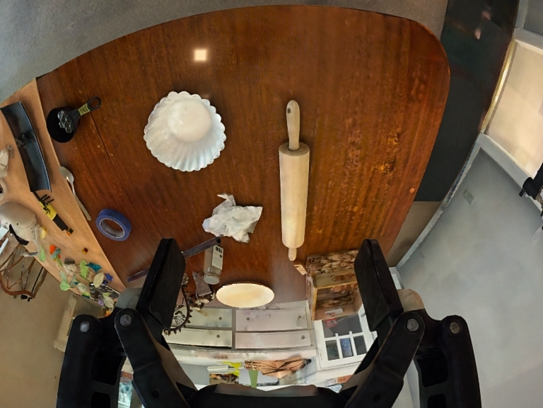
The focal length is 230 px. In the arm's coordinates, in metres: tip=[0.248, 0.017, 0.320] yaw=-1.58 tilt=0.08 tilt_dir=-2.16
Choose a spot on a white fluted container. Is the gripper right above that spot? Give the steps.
White fluted container: at (199, 129)
Where the gripper would land: (258, 79)
Offset right in the image ≈ -0.115 m
Offset up in the image ≈ -0.089 m
Image right, in the arm's axes = (cos(yaw), sin(yaw)) = (cos(-1.58), sin(-1.58)) = (-0.009, -1.000)
Image up, in the arm's axes = (-sin(yaw), cos(yaw)) = (1.000, -0.009)
Move = offset right × image right + offset up × image up = -0.115 × (-0.009, -1.000) + (-0.089) × (1.000, -0.009) = (-0.088, 0.116) m
New position = tip + move = (0.248, 0.017) + (-0.088, 0.116) = (0.160, 0.133) m
Distance to move = √((-0.088)² + 0.116²) = 0.146 m
Lined up (within 0.02 m)? 0.146 ≥ 0.02, so no
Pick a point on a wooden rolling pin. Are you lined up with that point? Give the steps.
Wooden rolling pin: at (298, 187)
Where the gripper would land: (258, 79)
Offset right in the image ≈ 0.071 m
Offset up in the image ≈ -0.194 m
Image right, in the arm's axes = (cos(yaw), sin(yaw)) = (cos(-1.58), sin(-1.58)) = (-0.009, -1.000)
Image up, in the arm's axes = (-sin(yaw), cos(yaw)) = (1.000, -0.009)
Move = offset right × image right + offset up × image up = 0.071 × (-0.009, -1.000) + (-0.194) × (1.000, -0.009) = (-0.195, -0.069) m
New position = tip + move = (0.248, 0.017) + (-0.195, -0.069) = (0.053, -0.052) m
Distance to move = √((-0.195)² + (-0.069)²) = 0.207 m
Lined up (within 0.02 m)? 0.207 ≥ 0.02, so no
